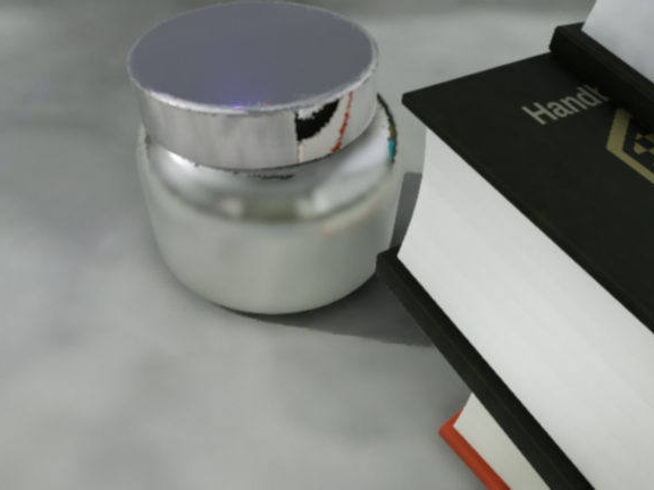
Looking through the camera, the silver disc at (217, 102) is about 0.13 meters away.
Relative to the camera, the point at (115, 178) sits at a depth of 0.20 meters.
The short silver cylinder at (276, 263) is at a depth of 0.15 meters.
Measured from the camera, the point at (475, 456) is 0.13 meters away.
